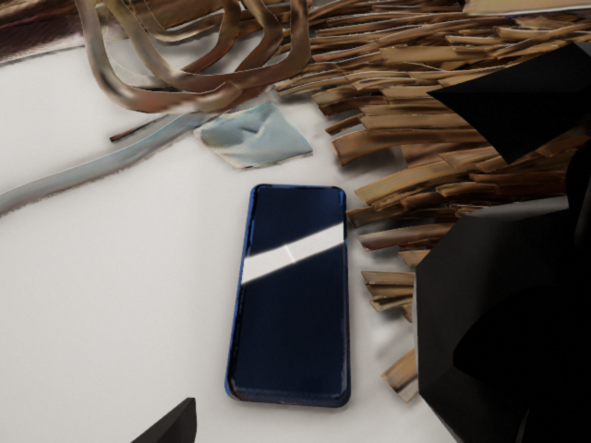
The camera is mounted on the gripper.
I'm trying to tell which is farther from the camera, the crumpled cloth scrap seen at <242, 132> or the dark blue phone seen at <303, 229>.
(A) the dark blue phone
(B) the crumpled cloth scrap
B
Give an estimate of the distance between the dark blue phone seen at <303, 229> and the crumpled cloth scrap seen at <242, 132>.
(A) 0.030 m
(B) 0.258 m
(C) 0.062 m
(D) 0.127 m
D
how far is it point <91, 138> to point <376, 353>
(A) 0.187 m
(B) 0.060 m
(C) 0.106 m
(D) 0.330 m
D
